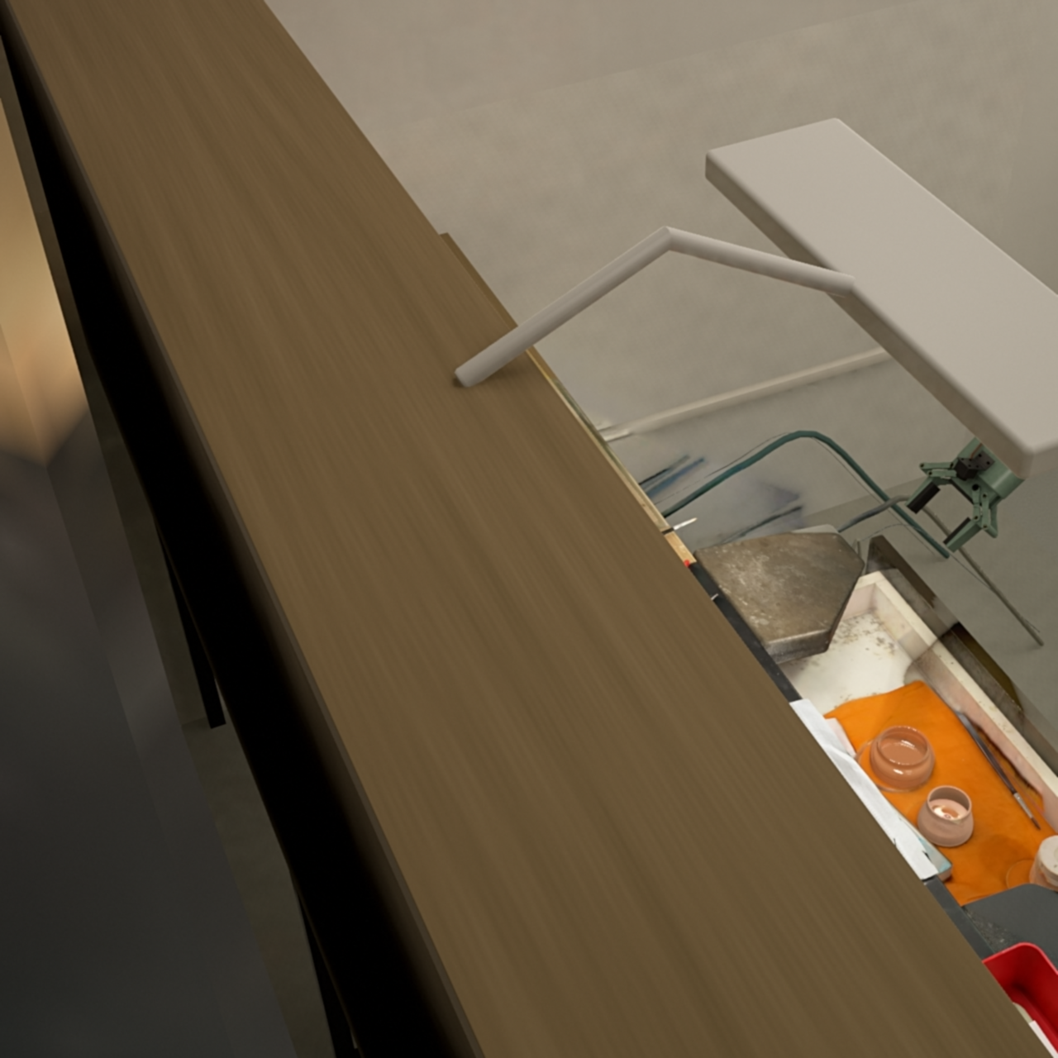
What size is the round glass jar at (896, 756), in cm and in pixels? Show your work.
True span ≈ 7.7 cm
Edge pixels: (869, 756), (934, 756)
Span in pixels = 934 − 869 = 65 px
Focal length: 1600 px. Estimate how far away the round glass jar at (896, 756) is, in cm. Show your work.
Depth = focal length × true span ÷ span in pixels = 1600 × 7.7 ÷ 65 = 189.5 cm
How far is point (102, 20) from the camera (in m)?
1.68
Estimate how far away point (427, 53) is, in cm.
235.4
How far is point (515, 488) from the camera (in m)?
1.09
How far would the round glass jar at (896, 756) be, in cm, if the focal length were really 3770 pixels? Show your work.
Depth = focal length × true span ÷ span in pixels = 3770 × 7.7 ÷ 65 = 446.6 cm
